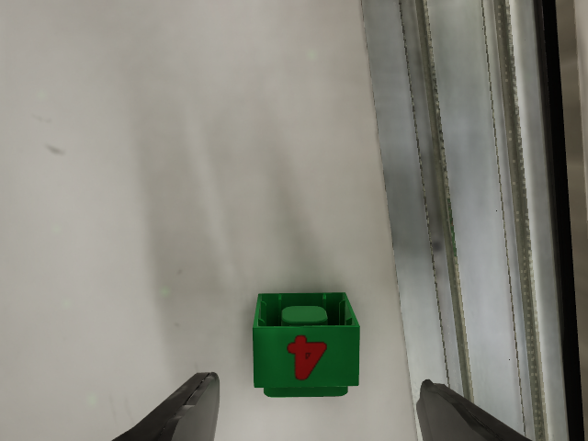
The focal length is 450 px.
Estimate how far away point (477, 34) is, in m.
0.167
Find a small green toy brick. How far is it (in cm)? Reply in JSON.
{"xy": [326, 341], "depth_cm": 13.3}
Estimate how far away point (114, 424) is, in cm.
17.1
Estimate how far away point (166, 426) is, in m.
0.086
